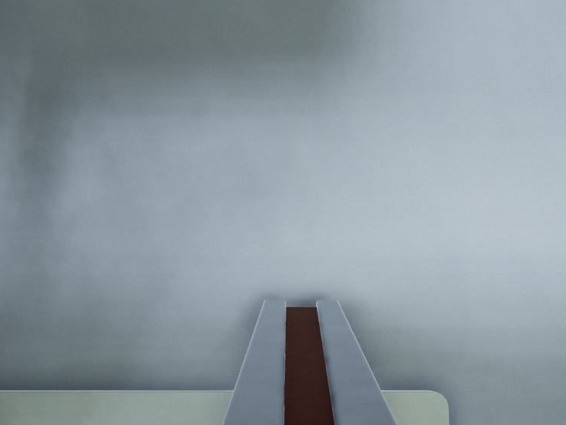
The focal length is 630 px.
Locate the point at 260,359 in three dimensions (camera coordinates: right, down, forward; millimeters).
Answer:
(-3, 17, 74)

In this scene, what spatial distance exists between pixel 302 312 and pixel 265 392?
3.1cm

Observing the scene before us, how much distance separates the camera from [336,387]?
0.217 feet

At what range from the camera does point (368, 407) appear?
0.06 meters

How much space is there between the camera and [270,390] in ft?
0.21

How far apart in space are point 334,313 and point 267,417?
3.4 cm

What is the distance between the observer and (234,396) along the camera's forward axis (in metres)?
0.06

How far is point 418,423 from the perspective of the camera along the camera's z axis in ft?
0.34

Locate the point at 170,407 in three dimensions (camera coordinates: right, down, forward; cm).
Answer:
(-1.9, 3.2, 10.3)

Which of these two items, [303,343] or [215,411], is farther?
[215,411]

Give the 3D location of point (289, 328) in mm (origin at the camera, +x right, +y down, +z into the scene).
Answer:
(1, 16, 88)

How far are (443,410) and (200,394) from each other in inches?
1.58

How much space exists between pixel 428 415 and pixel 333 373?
0.134 feet

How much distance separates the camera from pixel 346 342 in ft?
0.26

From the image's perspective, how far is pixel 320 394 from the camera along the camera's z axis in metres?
0.07

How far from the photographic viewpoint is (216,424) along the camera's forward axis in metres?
0.10

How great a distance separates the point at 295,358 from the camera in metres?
0.08
